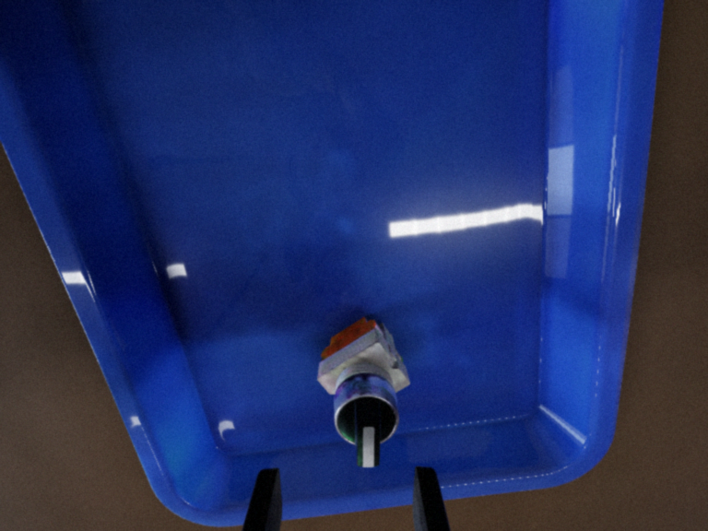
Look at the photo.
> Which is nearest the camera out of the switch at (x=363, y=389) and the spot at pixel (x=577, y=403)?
The switch at (x=363, y=389) is nearer the lens.
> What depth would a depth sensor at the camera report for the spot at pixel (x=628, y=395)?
It's roughly 22 cm from the lens.
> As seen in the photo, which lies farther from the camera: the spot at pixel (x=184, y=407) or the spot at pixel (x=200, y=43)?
That's the spot at pixel (x=184, y=407).
